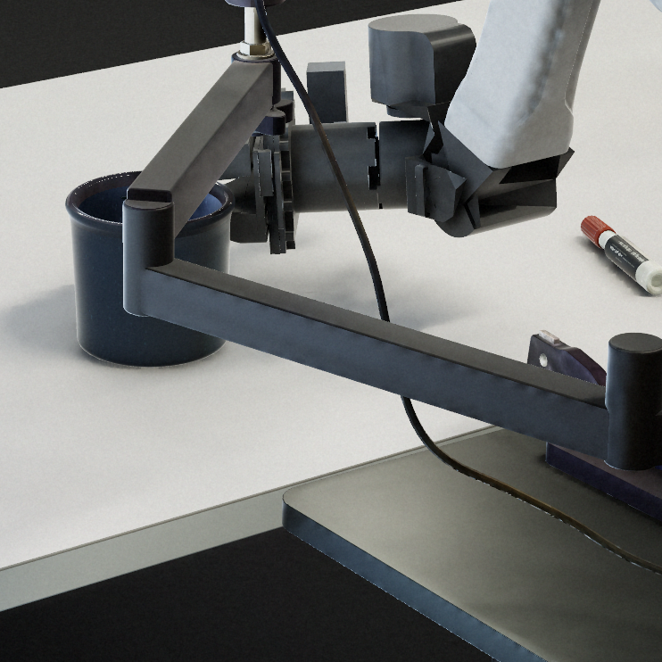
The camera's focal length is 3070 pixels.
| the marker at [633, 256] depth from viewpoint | 202 centimetres |
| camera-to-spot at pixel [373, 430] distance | 179 centimetres |
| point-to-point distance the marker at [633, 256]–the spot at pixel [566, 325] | 10 centimetres |
